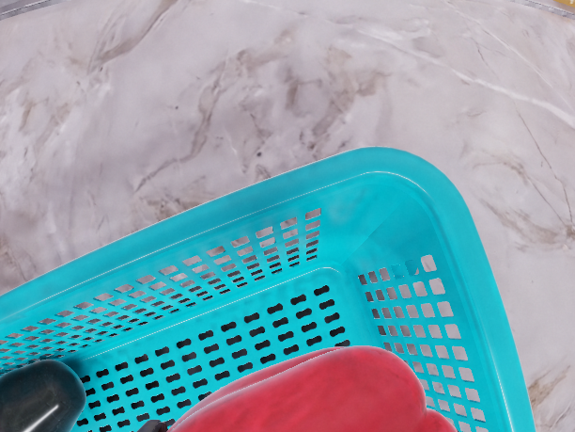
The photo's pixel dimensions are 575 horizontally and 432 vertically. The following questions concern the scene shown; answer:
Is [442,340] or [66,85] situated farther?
[66,85]

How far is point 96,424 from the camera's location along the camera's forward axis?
0.730ft

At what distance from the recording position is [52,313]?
0.149 meters

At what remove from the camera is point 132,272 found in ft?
0.478

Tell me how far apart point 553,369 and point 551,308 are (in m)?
0.046

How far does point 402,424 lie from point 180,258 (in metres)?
0.109

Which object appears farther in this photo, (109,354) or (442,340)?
(109,354)

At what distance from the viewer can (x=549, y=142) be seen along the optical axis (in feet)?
0.887

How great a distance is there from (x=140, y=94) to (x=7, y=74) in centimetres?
13.2

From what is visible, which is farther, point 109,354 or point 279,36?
point 279,36

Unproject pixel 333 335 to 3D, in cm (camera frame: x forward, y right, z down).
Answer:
(24.2, 2.8, 7.3)

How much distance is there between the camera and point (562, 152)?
0.884ft

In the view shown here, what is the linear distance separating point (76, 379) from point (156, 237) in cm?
13.1

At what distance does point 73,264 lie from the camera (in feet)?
0.459

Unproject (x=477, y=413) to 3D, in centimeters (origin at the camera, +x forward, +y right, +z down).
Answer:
(23.5, 13.2, 13.2)

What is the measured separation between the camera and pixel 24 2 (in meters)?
0.300

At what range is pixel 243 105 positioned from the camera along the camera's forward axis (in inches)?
10.50
